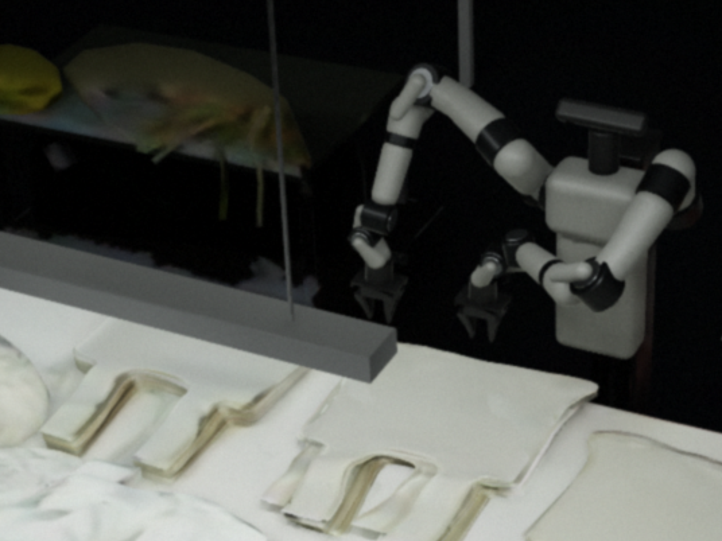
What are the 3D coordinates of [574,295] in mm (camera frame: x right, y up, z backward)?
(397, -46, -4078)

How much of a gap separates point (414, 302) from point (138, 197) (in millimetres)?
825

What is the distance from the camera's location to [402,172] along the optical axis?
173.82 inches

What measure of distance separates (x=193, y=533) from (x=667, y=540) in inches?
34.49

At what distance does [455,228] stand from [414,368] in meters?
1.961

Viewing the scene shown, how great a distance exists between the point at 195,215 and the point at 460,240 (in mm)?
818

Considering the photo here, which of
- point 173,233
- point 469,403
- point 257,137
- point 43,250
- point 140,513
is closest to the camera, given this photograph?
point 43,250

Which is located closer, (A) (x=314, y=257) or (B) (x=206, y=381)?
(B) (x=206, y=381)

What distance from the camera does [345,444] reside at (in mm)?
4319

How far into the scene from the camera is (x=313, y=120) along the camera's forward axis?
589.0cm

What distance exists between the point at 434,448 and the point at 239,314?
5.758 ft

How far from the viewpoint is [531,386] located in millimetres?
4464

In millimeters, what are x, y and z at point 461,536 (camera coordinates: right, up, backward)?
(188, -497, -4100)

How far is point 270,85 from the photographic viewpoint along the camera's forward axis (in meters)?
6.072

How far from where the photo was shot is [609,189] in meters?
4.206

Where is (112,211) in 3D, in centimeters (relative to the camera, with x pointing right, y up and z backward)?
(-69.7, 16.4, -614.1)

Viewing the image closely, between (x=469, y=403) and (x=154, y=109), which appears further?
(x=154, y=109)

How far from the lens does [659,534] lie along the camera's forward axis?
4068mm

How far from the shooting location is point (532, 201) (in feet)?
14.297

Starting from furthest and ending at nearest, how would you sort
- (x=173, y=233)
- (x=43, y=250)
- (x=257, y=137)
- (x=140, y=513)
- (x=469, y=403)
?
(x=173, y=233) > (x=257, y=137) > (x=469, y=403) > (x=140, y=513) > (x=43, y=250)

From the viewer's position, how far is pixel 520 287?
20.260 ft

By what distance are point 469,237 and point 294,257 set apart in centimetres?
62.5

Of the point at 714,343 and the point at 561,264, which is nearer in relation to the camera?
the point at 561,264
